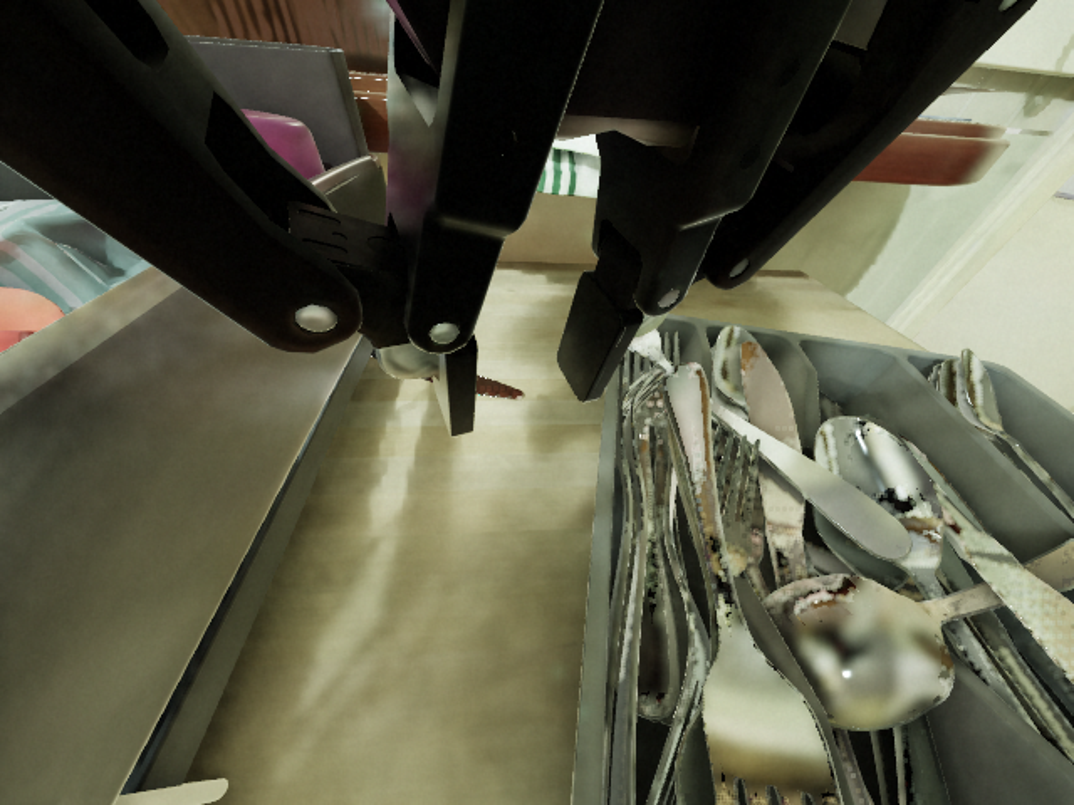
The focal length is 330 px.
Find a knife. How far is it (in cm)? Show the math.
Location: (782, 529)
Opposite edges: (779, 473), (794, 581)
Apparent span = √((794 - 779)² + (581 - 473)²) = 109 px
Physical span ≈ 4.9 cm
Distance from the camera = focal length · physical span / apparent span = 330 · 4.9 / 109 = 14.8 cm
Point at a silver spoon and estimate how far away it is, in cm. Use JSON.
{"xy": [860, 680], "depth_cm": 9.9}
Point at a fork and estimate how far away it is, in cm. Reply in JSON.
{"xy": [744, 723], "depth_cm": 9.0}
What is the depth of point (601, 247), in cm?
8.4
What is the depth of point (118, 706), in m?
0.062
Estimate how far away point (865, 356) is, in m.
0.226
